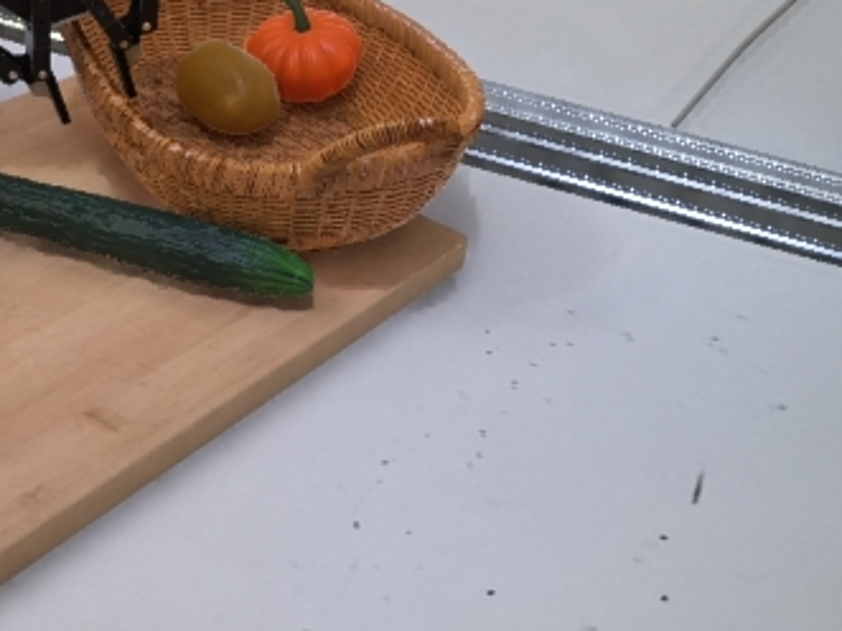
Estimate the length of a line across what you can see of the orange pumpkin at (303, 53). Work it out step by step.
Actual span ≈ 8.0 cm
Edge pixels: (260, 25), (348, 82)
Apparent span = √((348 − 260)² + (82 − 25)²) = 105 px
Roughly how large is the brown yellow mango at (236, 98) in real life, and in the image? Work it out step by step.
Actual span ≈ 8.2 cm
Edge pixels: (189, 51), (265, 127)
Apparent span = √((265 − 189)² + (127 − 51)²) = 107 px
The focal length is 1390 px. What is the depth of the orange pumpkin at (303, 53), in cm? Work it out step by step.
Depth = focal length × actual span / apparent span = 1390 × 8.0 / 105 = 105.9 cm
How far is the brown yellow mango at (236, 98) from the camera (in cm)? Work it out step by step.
Depth = focal length × actual span / apparent span = 1390 × 8.2 / 107 = 106.5 cm
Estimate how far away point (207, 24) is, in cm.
112.7
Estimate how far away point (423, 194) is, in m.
0.878
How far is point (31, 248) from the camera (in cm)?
87.0
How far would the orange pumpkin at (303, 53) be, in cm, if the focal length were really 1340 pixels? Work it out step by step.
Depth = focal length × actual span / apparent span = 1340 × 8.0 / 105 = 102.1 cm
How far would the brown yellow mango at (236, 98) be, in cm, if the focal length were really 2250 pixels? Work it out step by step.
Depth = focal length × actual span / apparent span = 2250 × 8.2 / 107 = 172.4 cm
